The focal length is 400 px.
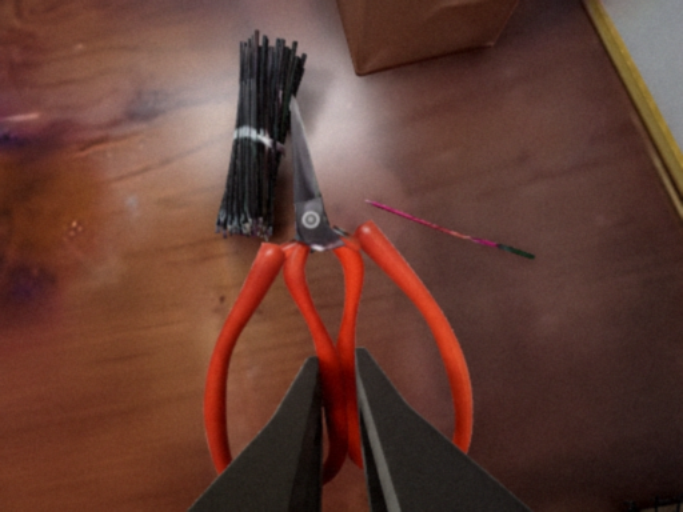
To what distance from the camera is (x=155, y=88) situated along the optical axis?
0.213 m

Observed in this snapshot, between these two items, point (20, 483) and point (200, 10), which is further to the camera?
point (200, 10)

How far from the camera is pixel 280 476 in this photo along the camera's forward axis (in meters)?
0.061

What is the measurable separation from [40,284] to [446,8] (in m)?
0.235

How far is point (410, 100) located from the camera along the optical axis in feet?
0.693

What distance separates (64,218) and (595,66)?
29.1 cm

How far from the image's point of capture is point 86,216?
8.07 inches

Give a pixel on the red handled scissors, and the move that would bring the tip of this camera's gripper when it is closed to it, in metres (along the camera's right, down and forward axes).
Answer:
(340, 244), offset (0.001, -0.036, -0.002)

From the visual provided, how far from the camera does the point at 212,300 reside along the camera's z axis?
0.199 metres

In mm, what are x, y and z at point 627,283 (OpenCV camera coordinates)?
(143, 14, 198)

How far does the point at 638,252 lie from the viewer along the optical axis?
0.200 metres

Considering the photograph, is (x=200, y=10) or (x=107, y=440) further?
(x=200, y=10)

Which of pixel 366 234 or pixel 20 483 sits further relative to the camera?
pixel 20 483

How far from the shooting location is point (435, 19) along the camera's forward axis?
181mm

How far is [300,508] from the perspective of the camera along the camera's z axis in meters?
0.064

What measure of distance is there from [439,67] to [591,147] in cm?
9.0

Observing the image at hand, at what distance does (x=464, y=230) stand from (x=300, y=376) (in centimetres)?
13.5

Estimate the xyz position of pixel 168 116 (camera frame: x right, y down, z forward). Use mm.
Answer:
(-92, -74, 211)
